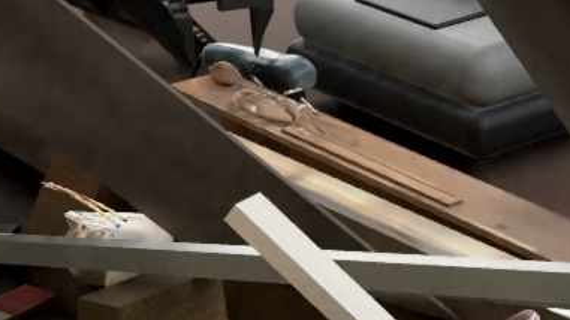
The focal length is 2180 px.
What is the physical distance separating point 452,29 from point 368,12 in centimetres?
16.1

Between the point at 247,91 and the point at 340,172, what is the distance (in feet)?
0.83

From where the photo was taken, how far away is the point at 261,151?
261.2cm

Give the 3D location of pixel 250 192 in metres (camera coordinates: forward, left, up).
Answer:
(2.225, 0.035, -0.033)

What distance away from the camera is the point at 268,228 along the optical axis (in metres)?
1.63

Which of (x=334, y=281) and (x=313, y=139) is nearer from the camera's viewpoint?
(x=334, y=281)

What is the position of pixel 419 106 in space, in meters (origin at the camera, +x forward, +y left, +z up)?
(3.110, -0.192, 0.076)

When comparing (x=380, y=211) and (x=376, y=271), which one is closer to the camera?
(x=376, y=271)

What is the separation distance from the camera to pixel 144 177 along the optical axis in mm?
2426

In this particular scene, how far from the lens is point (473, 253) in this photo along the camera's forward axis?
225.7 cm

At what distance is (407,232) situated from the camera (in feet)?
7.63

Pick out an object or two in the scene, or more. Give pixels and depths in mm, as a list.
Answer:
- grey board (15,14): 2108 mm

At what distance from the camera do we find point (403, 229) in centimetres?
233.6

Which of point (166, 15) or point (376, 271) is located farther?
point (166, 15)

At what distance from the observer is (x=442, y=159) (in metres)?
3.15

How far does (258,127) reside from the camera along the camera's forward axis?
263.9 centimetres

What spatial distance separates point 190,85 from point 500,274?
46.83 inches

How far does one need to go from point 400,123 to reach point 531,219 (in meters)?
0.88
